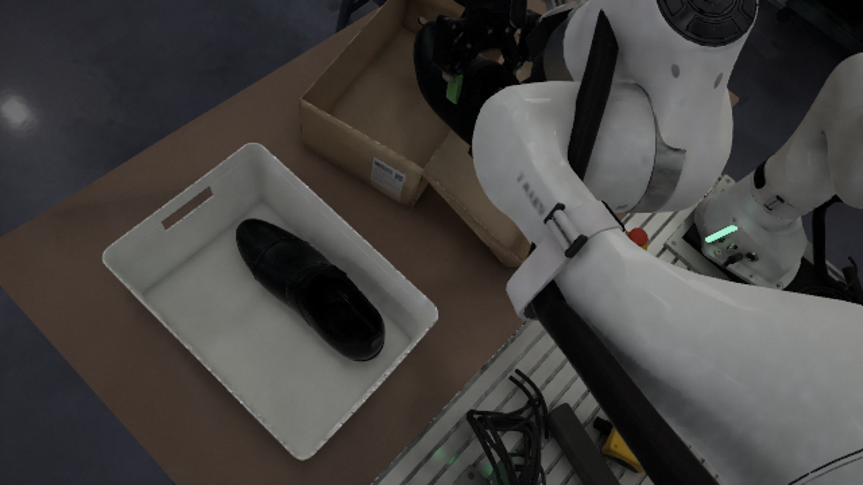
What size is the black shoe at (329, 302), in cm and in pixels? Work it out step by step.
Real size: about 26.8 cm
Opposite edges: (240, 223), (382, 348)
Apparent size = sqrt((382 - 240)^2 + (348 - 223)^2) = 189 px
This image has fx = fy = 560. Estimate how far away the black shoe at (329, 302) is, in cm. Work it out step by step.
Distance = focal length * real size / apparent size = 560 * 26.8 / 189 = 79.4 cm
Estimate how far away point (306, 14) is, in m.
2.146
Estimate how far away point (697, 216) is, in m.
1.115
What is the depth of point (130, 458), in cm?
144.5
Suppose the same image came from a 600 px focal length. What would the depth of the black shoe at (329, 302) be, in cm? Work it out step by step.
Distance = focal length * real size / apparent size = 600 * 26.8 / 189 = 85.1 cm
